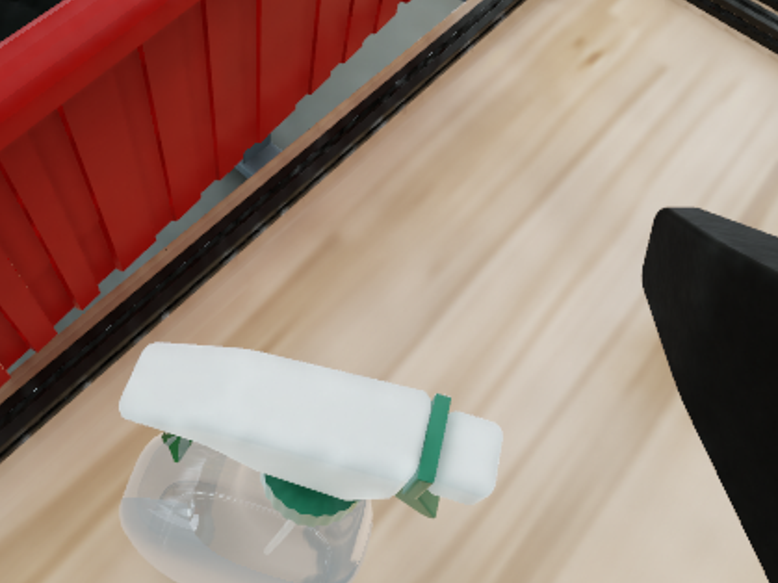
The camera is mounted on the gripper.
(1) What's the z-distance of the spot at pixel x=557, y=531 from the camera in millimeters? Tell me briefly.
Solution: The depth is 402 millimetres.
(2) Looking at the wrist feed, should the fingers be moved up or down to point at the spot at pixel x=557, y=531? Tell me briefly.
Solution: The answer is down.
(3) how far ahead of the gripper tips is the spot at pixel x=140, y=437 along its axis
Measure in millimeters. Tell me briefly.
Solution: Around 234 millimetres forward.
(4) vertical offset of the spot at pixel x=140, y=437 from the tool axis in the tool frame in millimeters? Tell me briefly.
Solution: Offset is 258 millimetres down.
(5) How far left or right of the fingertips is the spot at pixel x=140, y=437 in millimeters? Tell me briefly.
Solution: From here, 108 millimetres to the left.
